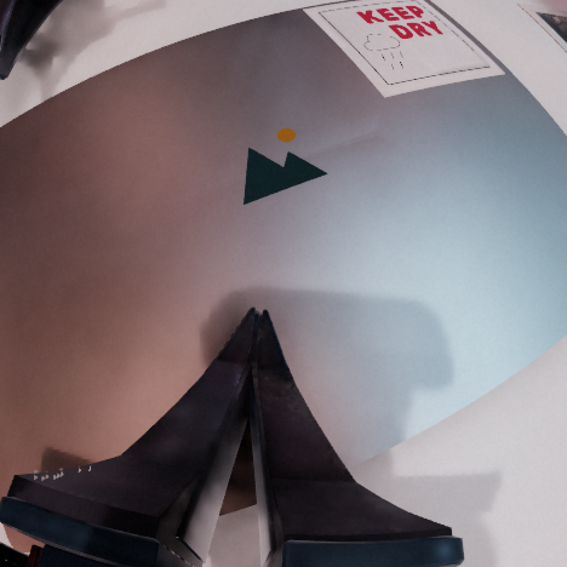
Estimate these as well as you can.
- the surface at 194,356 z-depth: 0.12 metres
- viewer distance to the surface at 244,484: 0.11 metres
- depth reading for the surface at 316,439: 0.07 metres
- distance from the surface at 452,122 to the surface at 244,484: 0.17 metres
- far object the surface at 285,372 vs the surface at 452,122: the surface at 452,122
